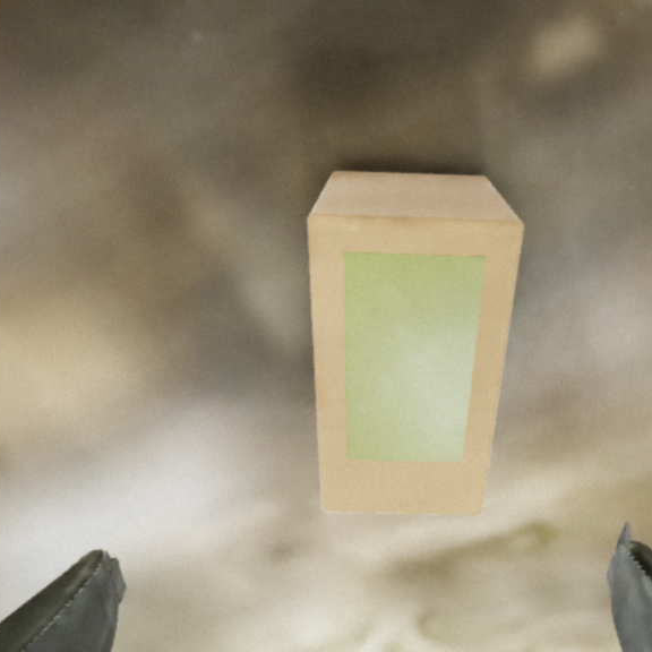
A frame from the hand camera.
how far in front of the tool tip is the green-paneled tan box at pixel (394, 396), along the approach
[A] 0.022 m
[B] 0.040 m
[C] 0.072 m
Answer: [C] 0.072 m
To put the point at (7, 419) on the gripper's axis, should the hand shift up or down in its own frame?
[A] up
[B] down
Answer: [B] down
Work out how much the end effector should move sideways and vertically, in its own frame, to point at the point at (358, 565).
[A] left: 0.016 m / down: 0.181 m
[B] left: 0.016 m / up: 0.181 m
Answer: [A] left: 0.016 m / down: 0.181 m
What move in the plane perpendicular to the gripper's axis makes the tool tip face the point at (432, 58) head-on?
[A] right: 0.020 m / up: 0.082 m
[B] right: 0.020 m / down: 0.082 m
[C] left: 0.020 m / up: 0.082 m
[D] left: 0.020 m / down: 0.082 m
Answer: [A] right: 0.020 m / up: 0.082 m
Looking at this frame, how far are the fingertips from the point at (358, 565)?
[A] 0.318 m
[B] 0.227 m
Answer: [B] 0.227 m
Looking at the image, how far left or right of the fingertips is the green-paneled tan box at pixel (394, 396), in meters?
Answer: right: 0.005 m
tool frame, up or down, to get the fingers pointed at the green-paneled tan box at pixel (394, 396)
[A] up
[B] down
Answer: [B] down
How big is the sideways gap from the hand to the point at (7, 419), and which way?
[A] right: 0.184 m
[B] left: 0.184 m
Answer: [B] left: 0.184 m
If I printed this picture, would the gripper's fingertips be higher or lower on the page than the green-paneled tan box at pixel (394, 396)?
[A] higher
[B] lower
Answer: [B] lower
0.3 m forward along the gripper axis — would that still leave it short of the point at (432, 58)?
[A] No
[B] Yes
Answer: [A] No
